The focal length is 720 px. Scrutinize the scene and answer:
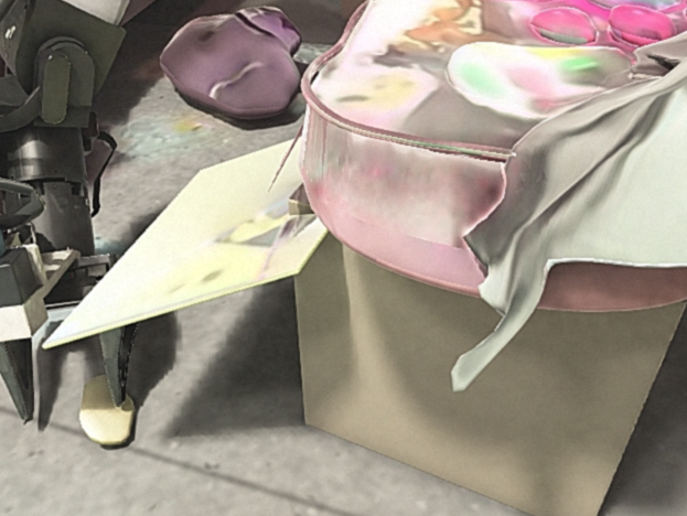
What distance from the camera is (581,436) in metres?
0.378

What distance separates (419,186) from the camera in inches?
10.35

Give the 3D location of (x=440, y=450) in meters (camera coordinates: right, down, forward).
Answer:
(0.058, 0.117, 0.439)

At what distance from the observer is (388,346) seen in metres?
0.404

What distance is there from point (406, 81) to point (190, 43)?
1.958 ft

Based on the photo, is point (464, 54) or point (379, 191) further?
point (464, 54)

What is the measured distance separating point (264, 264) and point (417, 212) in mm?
105

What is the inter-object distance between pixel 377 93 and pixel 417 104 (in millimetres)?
18

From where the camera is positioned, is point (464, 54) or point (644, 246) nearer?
point (644, 246)

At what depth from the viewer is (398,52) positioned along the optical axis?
328mm

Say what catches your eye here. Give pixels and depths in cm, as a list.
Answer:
- purple cloth [253,76]: 77.9 cm

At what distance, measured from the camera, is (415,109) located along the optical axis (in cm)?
28.2

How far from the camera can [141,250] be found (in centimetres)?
40.9

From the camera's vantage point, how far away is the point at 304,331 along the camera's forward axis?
1.409ft

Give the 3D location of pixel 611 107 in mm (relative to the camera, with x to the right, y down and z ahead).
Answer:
(93, -52, 262)

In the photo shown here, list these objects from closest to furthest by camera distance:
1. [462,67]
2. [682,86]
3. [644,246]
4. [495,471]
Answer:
[644,246], [682,86], [462,67], [495,471]

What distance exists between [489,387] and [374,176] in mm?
169

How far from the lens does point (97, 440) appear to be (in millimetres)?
466
